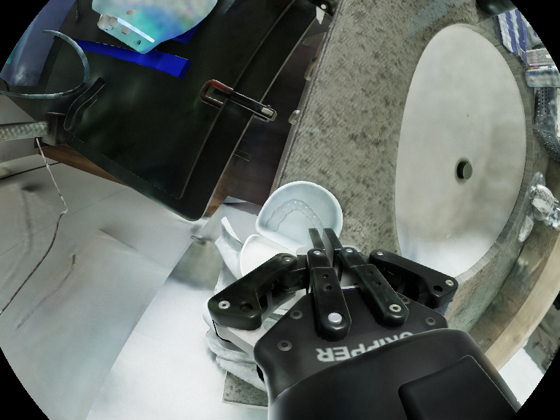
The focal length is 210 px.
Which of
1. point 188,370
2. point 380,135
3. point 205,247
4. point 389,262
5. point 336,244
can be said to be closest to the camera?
point 389,262

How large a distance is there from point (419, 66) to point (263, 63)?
24.5 centimetres

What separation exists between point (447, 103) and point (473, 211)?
23.8cm

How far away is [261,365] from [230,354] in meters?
0.26

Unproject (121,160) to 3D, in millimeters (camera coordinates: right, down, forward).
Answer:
(-260, -82, 279)

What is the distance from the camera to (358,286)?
0.316 feet

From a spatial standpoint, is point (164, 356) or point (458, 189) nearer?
point (164, 356)

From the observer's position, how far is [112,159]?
0.28 meters

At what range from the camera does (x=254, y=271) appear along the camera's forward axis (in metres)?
0.11

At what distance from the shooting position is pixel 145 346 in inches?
10.22

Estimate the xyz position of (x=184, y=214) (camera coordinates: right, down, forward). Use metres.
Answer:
(-0.156, 0.008, 0.326)

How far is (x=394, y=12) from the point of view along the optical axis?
14.0 centimetres

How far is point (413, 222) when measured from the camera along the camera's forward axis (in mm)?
348

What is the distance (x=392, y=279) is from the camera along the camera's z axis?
0.385ft

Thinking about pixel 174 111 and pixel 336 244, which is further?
pixel 174 111

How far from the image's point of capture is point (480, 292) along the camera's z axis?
10.80 inches

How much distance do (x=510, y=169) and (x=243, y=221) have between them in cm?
89.6

